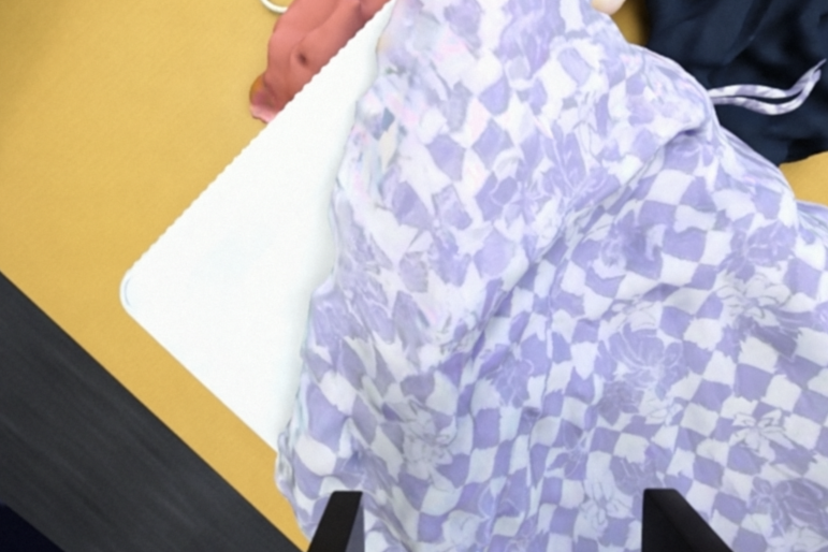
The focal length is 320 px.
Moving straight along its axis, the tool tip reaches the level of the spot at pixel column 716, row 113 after 18.9 cm.
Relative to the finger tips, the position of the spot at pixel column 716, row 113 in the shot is higher.
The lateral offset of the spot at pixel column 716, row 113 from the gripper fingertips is 21.3 cm to the right.
